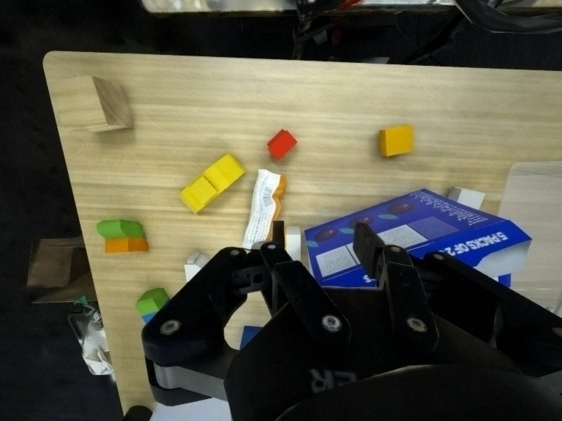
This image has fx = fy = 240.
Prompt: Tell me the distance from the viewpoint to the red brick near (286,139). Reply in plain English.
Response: It's about 287 mm away.

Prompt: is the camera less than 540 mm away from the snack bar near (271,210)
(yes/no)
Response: Yes

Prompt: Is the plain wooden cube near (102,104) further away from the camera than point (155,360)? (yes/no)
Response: Yes

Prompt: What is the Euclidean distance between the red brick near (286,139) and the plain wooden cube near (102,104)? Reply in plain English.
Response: Somewhere around 206 mm.

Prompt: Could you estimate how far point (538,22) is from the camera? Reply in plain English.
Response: It's 76 mm away.

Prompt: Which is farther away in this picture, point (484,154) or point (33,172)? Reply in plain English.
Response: The farther one is point (33,172).

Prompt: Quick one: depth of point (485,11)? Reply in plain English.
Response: It's about 73 mm away.

